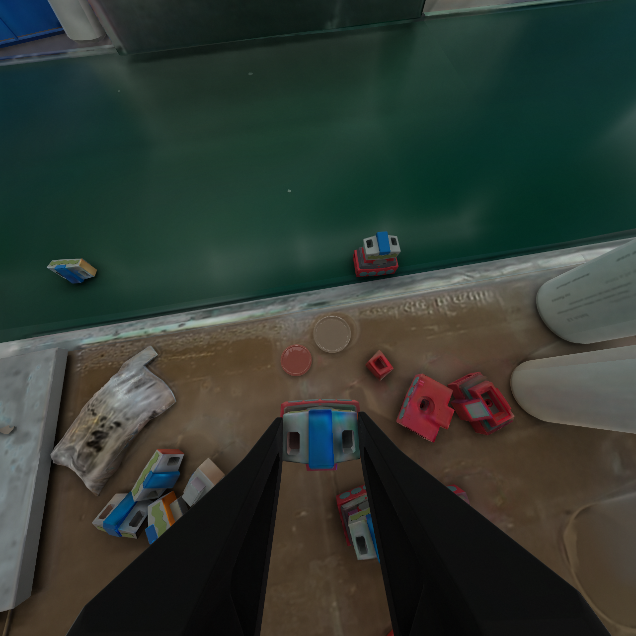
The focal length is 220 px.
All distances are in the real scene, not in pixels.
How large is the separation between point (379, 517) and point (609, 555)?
0.889 ft

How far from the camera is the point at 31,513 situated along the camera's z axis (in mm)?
181

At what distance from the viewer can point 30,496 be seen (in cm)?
18.3

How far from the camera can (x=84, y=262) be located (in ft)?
0.857

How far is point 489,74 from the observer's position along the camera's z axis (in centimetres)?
40.1

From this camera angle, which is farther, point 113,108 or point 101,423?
point 113,108

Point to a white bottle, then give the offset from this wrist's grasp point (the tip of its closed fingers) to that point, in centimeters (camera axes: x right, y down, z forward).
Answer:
[596,395], offset (19.1, 0.1, 4.3)

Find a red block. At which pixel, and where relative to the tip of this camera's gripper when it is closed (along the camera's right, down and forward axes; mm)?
(427,396), offset (95, 17, 85)

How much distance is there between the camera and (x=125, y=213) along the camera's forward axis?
30.6cm

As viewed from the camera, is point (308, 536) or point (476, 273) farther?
point (476, 273)

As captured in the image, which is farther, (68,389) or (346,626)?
(68,389)

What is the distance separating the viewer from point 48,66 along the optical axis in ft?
1.377

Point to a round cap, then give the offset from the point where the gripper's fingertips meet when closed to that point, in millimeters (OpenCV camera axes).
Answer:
(336,329), offset (19, -41, 133)

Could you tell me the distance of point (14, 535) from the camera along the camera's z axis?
17.5 centimetres

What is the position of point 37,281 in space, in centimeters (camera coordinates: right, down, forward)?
(-34.9, -4.5, 27.3)

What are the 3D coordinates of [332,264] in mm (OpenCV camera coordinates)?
(18, -68, 278)

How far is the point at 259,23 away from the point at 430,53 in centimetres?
32.7

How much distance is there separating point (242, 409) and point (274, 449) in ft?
0.488

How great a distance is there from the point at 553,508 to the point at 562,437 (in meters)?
0.062

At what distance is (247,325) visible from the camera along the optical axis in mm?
246
